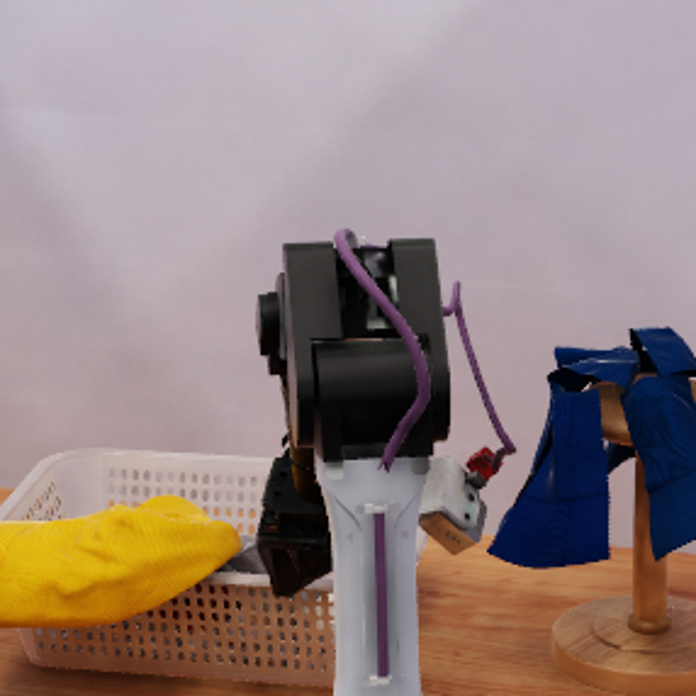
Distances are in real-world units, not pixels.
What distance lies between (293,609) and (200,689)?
0.330ft

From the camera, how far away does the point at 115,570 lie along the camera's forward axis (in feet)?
6.239

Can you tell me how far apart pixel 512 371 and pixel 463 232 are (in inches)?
5.18

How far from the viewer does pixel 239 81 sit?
2.257 metres

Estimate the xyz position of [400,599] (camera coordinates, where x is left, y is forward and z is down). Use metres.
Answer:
(-0.031, 1.507, 0.149)

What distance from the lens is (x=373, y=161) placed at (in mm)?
2245

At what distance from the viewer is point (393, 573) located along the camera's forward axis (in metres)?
1.503

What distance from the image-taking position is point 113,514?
76.54 inches

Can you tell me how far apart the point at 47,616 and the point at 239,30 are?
1.955ft

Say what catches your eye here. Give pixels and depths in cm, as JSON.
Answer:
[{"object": "blue hat", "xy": [570, 466], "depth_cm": 195.7}, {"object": "wooden hat stand", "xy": [626, 629], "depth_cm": 205.0}, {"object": "yellow hat", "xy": [125, 548], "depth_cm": 191.2}]

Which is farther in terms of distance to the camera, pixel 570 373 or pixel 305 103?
pixel 305 103

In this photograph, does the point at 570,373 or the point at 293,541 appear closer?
the point at 293,541

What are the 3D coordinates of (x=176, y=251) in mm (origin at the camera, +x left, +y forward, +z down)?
(155, 2323, -87)

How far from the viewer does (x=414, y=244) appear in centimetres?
152.9

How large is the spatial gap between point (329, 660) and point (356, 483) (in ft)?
1.711

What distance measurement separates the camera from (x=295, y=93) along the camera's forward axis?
2246 mm

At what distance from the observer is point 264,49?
2242mm
